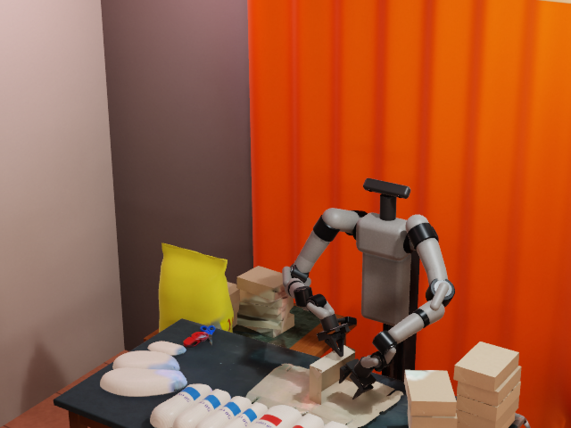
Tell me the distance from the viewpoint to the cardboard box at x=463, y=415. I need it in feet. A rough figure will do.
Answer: approx. 12ft
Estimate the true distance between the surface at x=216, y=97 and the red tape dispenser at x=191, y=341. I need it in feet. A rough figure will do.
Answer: approx. 4ft
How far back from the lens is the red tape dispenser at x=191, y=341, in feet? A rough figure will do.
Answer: approx. 14ft
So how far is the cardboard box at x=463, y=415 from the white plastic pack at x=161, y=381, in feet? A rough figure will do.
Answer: approx. 3ft
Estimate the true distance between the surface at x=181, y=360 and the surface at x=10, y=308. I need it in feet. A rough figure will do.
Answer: approx. 4ft
